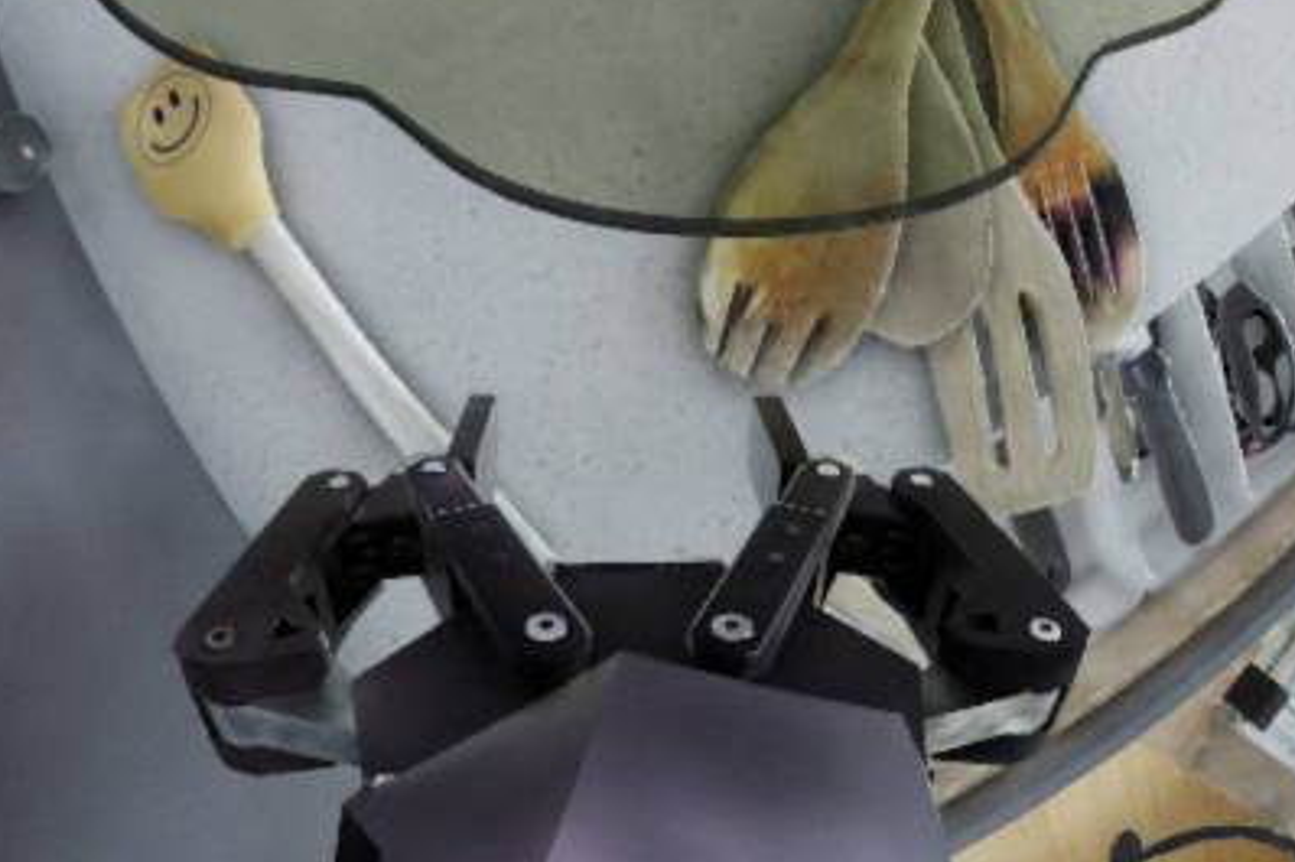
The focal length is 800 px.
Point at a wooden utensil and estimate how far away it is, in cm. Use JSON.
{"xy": [828, 291], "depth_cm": 24.5}
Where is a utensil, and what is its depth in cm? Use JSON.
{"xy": [206, 174], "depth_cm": 24.3}
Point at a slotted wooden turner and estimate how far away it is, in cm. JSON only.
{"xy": [951, 362], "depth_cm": 25.3}
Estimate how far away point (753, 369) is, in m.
0.26
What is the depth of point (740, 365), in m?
0.26
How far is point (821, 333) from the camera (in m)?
0.25
